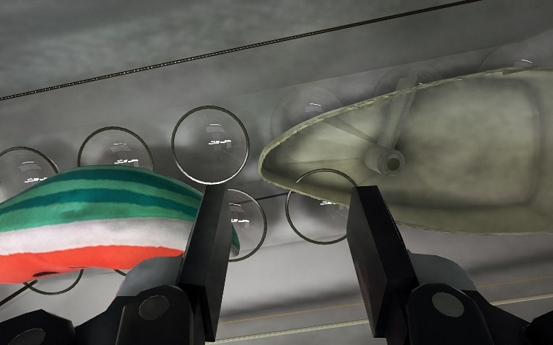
Query: Where is the spot at (x=69, y=49) left-right relative to the gripper fingers, and how far?
Options: right: 110 mm | left: 110 mm
Result: left: 110 mm
Query: Can you tell me the distance from the gripper's fingers to the spot at (x=249, y=9)?
Options: 596 mm | 339 mm | 192 mm | 109 mm
Result: 109 mm
Query: In this image, how far are the gripper's fingertips from the spot at (x=169, y=120)?
Options: 64 mm | 111 mm | 21 mm | 37 mm
Result: 111 mm
Query: The spot at (x=69, y=49) is how far from the camera?
Options: 115 mm | 160 mm | 315 mm | 225 mm
Result: 160 mm
